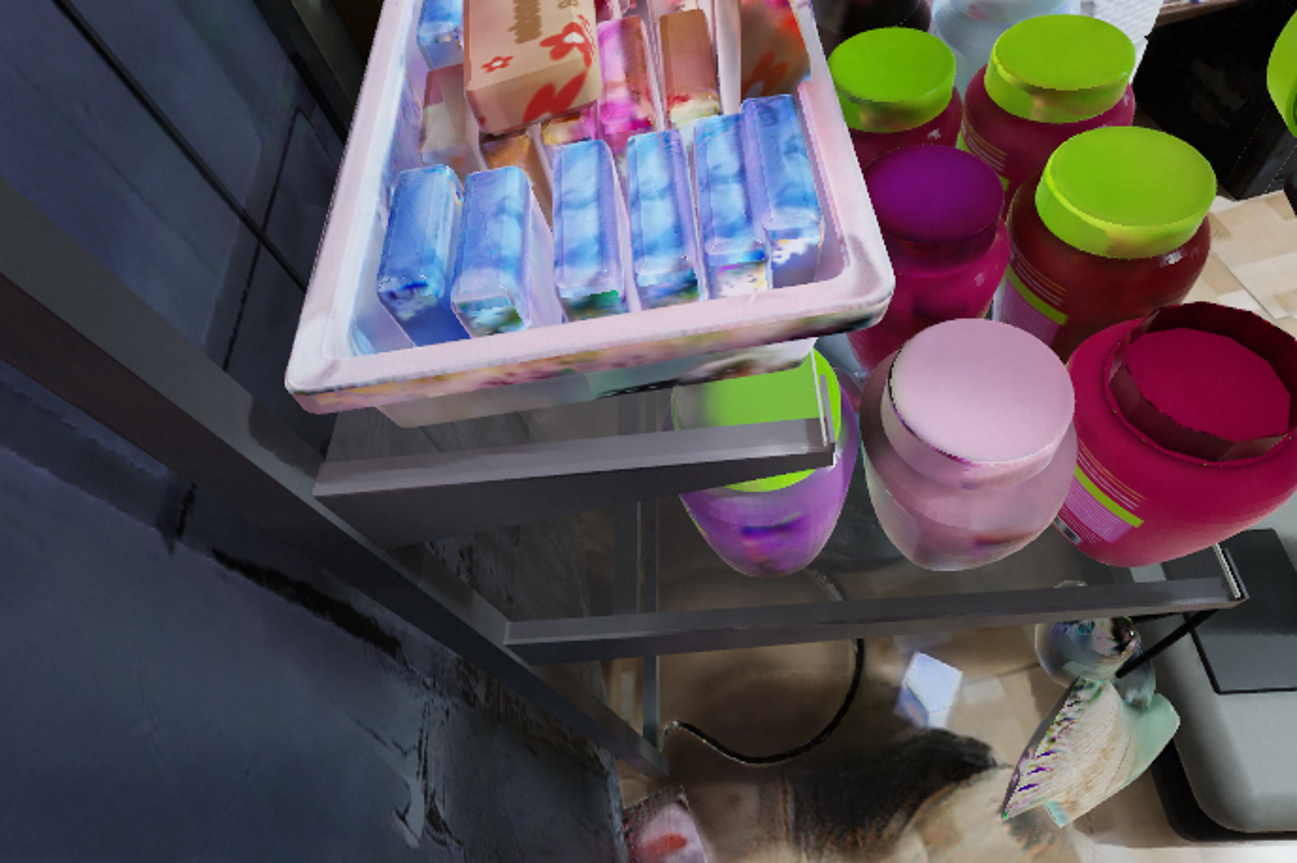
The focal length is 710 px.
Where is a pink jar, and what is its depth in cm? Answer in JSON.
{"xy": [1169, 460], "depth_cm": 34.0}
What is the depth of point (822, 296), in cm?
22.4
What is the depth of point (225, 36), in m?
0.486
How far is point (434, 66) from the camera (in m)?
0.347
